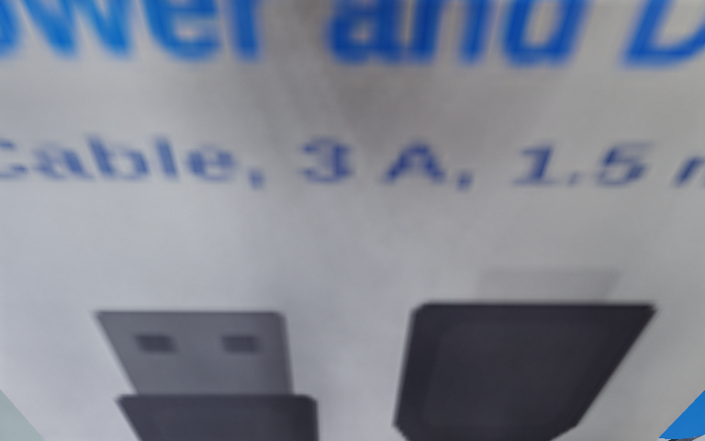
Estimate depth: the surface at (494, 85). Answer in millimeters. approx. 24 millimeters
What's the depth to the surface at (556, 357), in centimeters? approx. 4 centimeters
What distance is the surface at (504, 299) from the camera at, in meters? approx. 0.04 meters
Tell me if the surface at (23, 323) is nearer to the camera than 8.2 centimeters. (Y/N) Y
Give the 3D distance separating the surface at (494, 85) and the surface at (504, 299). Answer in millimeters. approx. 17 millimeters
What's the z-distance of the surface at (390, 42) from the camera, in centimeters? approx. 2 centimeters
